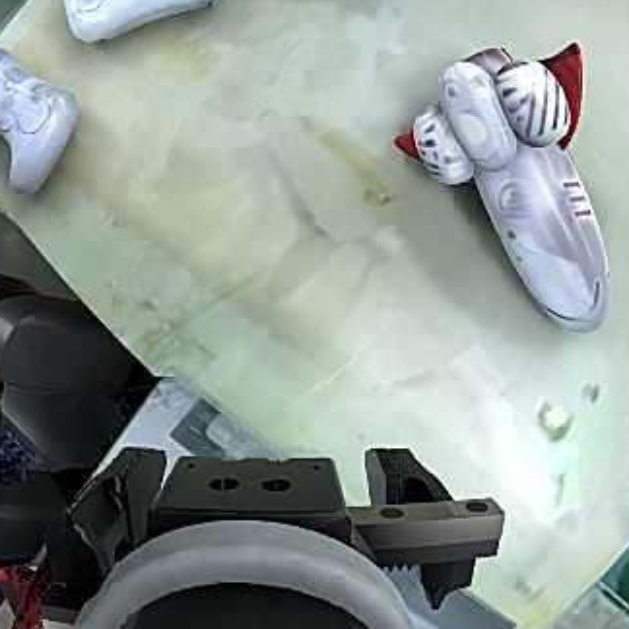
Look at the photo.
### camera to point (562,292) distance pls
(Unit: metres)
0.240m

### camera to point (231,117) distance pls
(Unit: metres)
0.276m

### camera to point (598,57) distance pls
(Unit: metres)
0.271m

### camera to point (41,346) distance pls
(Unit: metres)
0.407m

### camera to point (263,301) distance pls
(Unit: metres)
0.280m

### camera to point (160,299) distance pls
(Unit: metres)
0.281m

### Could you estimate how far point (589,43) is from the camera (metres)?
0.271m

